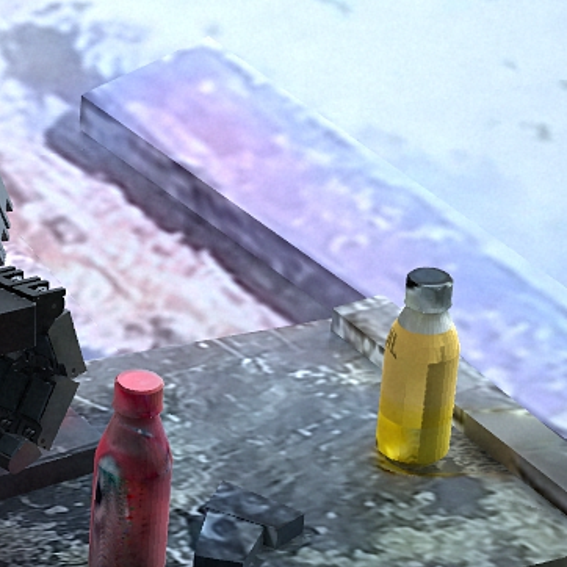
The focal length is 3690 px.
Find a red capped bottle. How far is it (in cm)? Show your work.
Pixel: (116, 550)
Endpoints: (92, 497), (168, 503)
Span in the image = √((168 - 92)² + (503 - 497)²) = 76 px
Physical span ≈ 5.6 cm
Distance from the camera = focal length · physical span / span in the image = 3690 · 5.6 / 76 = 271.9 cm
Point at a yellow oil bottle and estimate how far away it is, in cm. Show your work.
Pixel: (406, 444)
Endpoints: (380, 383), (455, 391)
Span in the image = √((455 - 380)² + (391 - 383)²) = 75 px
Physical span ≈ 5.8 cm
Distance from the camera = focal length · physical span / span in the image = 3690 · 5.8 / 75 = 285.4 cm
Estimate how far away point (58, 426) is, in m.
2.820
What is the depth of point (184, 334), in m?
4.613
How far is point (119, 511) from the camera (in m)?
2.706
